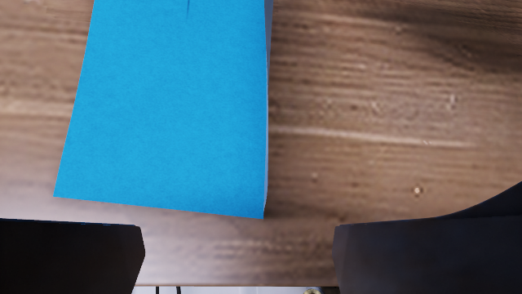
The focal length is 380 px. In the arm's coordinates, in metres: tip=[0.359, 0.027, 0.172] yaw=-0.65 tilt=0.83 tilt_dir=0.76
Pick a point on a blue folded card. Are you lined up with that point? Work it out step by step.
Blue folded card: pixel (193, 126)
Going straight down, the gripper lands at: (213, 253)
Error right in the picture ≈ -0.017 m
Error up in the picture ≈ 0.088 m
Picture right, in the arm's axes = (cos(yaw), sin(yaw)) = (cos(-0.65), sin(-0.65)) = (0.796, -0.605)
Picture up, in the arm's axes = (-sin(yaw), cos(yaw)) = (0.605, 0.796)
Move = error right × picture right + error up × picture up = -0.017 × (0.796, -0.605) + 0.088 × (0.605, 0.796) = (0.040, 0.080) m
New position = tip + move = (0.359, 0.027) + (0.040, 0.080) = (0.399, 0.107) m
Length of the move = √(0.040² + 0.080²) = 0.089 m
Lined up (within 0.02 m)? 0.089 ≥ 0.02, so no
